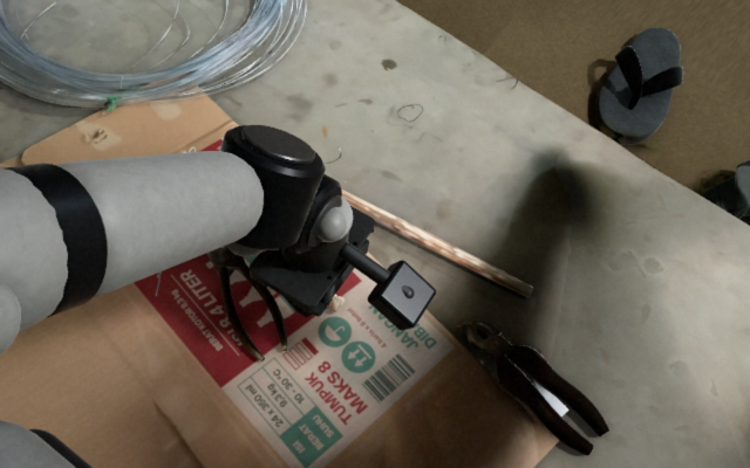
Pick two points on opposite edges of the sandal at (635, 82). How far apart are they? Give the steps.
Physical span: about 10.1 cm
Edge pixels: (611, 71), (671, 99)
Apparent span = sqrt((671 - 611)^2 + (99 - 71)^2) = 66 px
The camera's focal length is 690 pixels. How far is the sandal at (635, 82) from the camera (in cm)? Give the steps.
Depth = focal length * physical span / apparent span = 690 * 10.1 / 66 = 105.6 cm
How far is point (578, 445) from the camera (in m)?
0.611
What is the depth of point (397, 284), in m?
0.555
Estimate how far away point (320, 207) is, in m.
0.465
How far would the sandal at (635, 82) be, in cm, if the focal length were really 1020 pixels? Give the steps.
Depth = focal length * physical span / apparent span = 1020 * 10.1 / 66 = 156.1 cm
